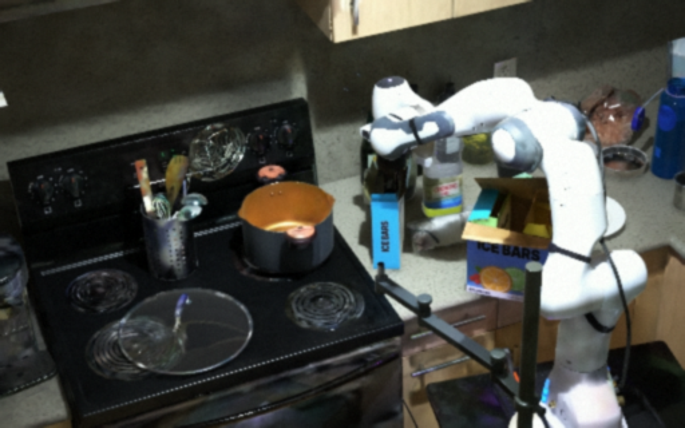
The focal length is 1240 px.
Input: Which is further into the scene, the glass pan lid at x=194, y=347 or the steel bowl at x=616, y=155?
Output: The steel bowl.
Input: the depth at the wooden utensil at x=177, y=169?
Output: 2.97 m.
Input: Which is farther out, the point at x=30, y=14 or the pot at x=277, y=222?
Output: The pot at x=277, y=222.
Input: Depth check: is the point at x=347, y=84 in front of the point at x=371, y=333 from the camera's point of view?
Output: No.
